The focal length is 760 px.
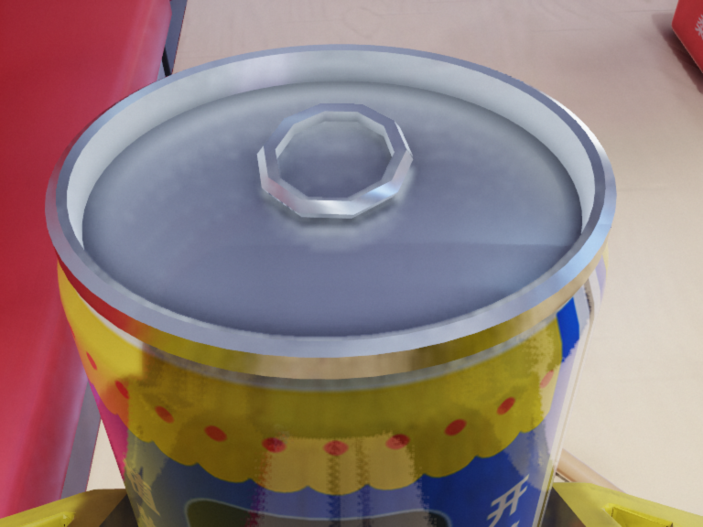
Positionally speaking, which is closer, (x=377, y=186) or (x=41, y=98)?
(x=377, y=186)

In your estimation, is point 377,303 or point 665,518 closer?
point 377,303

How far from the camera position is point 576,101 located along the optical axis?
33.5 cm

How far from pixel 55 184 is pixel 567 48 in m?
0.34

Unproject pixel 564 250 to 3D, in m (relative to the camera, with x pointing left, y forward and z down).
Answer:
(-0.018, 0.064, -0.001)

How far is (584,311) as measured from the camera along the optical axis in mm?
61

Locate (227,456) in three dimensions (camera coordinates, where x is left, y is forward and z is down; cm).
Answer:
(0.9, 5.7, 1.4)

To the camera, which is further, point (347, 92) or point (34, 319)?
point (34, 319)

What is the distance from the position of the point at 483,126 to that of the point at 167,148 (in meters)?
0.03

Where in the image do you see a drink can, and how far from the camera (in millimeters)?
(420, 216), 66 millimeters

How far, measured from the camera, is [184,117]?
82 millimetres

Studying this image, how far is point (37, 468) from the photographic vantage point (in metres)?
0.58

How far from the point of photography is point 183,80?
82 millimetres

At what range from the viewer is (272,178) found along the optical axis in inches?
2.66

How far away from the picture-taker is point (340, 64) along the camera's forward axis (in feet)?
0.29

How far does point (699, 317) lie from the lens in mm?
247

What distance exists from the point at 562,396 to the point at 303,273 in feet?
0.08

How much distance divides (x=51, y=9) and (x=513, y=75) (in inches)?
34.49
